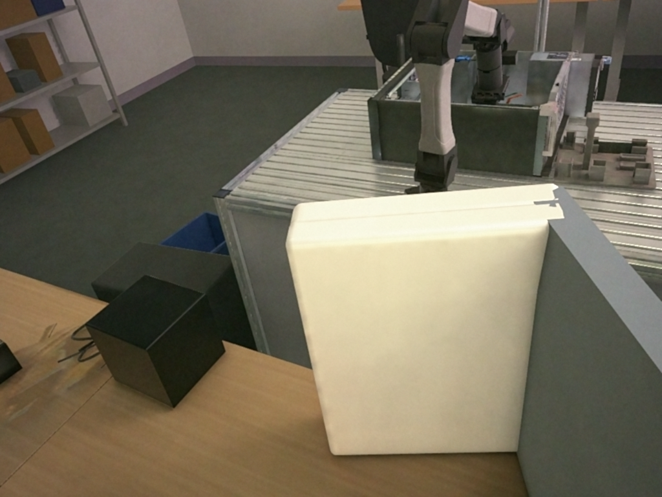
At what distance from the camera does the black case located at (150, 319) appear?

944 millimeters

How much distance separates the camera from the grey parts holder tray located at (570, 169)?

1291 millimeters

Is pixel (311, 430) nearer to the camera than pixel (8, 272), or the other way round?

Pixel (311, 430)

